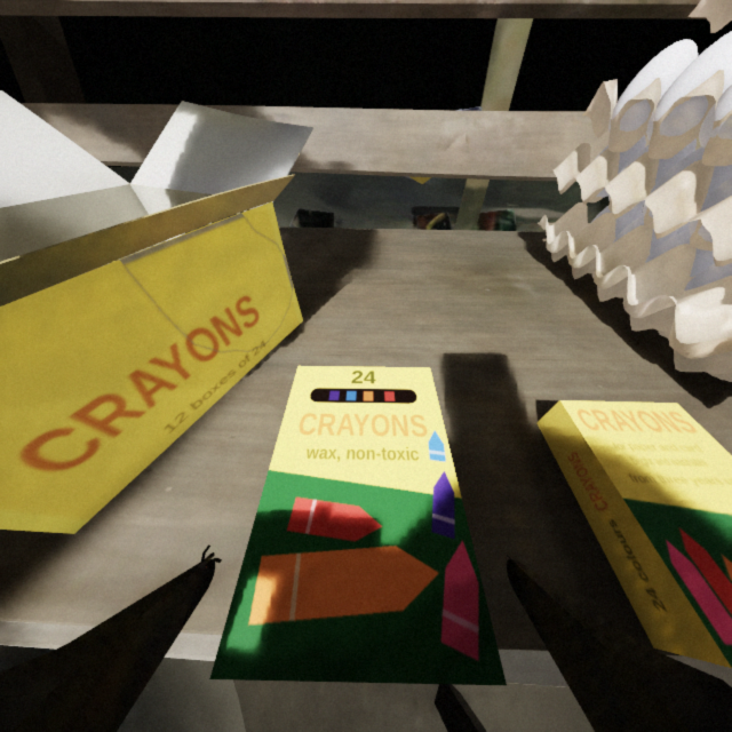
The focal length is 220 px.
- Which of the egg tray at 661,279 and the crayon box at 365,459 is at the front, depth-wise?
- the crayon box
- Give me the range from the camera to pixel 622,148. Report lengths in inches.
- 8.0 in
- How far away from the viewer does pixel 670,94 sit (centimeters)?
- 15.8 cm
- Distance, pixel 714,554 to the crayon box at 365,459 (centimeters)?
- 13.9 cm
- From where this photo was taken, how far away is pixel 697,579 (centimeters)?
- 7.9 cm
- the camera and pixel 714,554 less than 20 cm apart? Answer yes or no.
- yes
